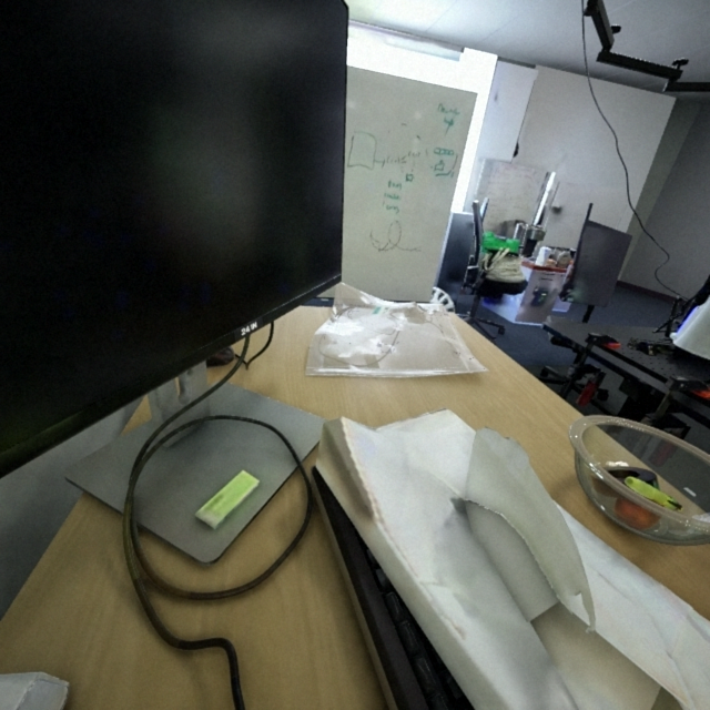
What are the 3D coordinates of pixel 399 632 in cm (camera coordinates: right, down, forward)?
(3.3, 20.6, 24.9)

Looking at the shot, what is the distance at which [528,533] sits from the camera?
277 millimetres

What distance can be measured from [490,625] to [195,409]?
0.38 meters

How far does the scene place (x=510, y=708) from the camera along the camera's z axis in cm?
19.3

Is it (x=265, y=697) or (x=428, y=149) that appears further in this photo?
(x=428, y=149)

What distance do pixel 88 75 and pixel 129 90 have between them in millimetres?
23

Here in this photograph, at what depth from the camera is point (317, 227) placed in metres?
0.45

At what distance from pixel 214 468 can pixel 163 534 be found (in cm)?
8.5

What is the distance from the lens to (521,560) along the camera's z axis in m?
0.28

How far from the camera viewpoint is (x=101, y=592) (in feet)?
0.90

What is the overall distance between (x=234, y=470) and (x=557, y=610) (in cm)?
33.4

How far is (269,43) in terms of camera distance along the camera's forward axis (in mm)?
296

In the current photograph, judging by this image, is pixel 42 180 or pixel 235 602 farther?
pixel 235 602

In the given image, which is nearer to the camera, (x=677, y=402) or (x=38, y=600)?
(x=38, y=600)

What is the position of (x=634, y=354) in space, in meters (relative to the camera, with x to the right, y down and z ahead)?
(0.670, -0.001, 0.806)

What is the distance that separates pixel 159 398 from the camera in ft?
1.25

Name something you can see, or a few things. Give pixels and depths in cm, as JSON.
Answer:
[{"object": "clear plastic bag", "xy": [421, 342], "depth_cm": 75.5}, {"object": "light green block", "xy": [230, 503], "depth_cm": 34.7}, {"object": "black keyboard", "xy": [391, 625], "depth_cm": 25.3}, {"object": "black cable", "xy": [165, 587], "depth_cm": 27.6}]

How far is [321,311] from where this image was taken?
3.055 feet
